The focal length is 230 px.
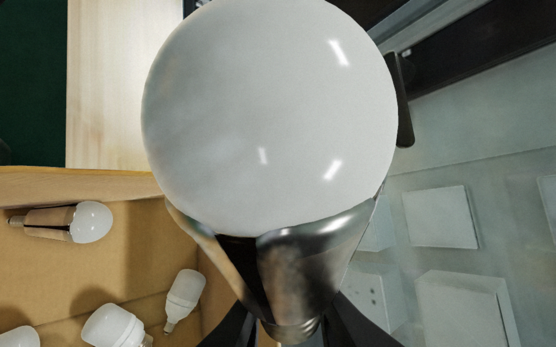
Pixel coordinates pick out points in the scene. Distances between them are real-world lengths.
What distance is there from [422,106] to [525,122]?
0.395 ft

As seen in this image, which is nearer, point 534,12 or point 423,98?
point 534,12

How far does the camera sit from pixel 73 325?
1.067 feet

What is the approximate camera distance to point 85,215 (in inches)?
12.14

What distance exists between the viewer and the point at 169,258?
1.345 ft

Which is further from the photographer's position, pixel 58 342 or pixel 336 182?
pixel 58 342

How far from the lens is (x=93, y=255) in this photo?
0.348 metres

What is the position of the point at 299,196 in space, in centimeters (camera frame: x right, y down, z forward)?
(0.3, 0.4, 3.6)

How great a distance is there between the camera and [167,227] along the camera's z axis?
417mm

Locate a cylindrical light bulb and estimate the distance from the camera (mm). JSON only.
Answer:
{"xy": [187, 280], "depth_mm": 379}

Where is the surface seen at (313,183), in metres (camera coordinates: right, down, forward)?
(0.005, 0.002, 0.036)

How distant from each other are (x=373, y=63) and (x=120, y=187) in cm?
27.9

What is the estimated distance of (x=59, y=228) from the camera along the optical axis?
0.298 m

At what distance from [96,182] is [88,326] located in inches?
9.14

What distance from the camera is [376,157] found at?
0.040 m

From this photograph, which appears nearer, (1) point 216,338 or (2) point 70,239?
(1) point 216,338

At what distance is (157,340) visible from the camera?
0.378 metres

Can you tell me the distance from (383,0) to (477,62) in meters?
0.218

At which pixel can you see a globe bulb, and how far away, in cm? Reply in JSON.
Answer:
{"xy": [83, 214], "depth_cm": 30.8}
